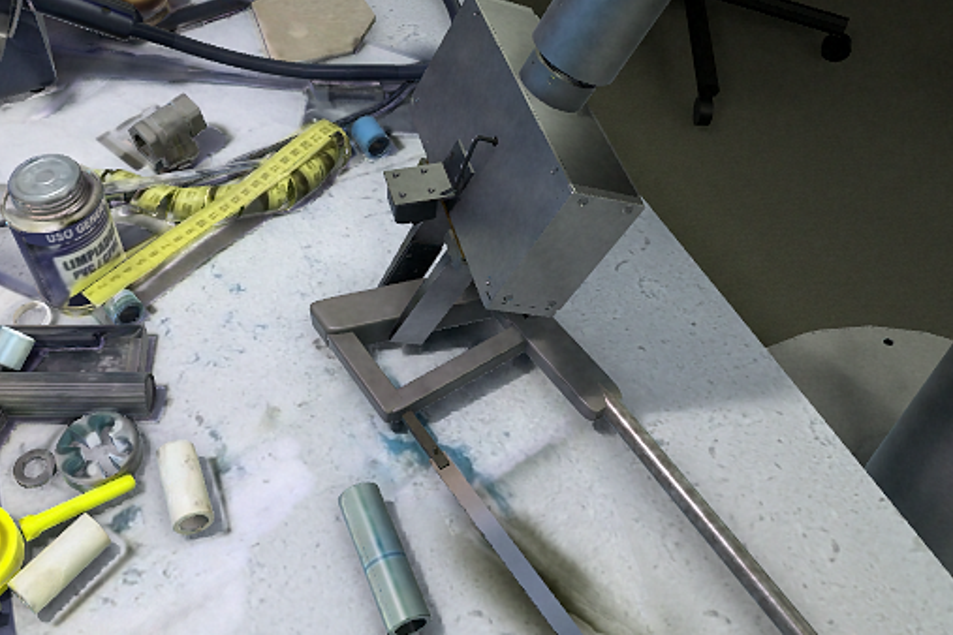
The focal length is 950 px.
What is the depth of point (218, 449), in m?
0.565
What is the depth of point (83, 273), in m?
0.616
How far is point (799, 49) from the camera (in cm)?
198.8
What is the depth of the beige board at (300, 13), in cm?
84.7
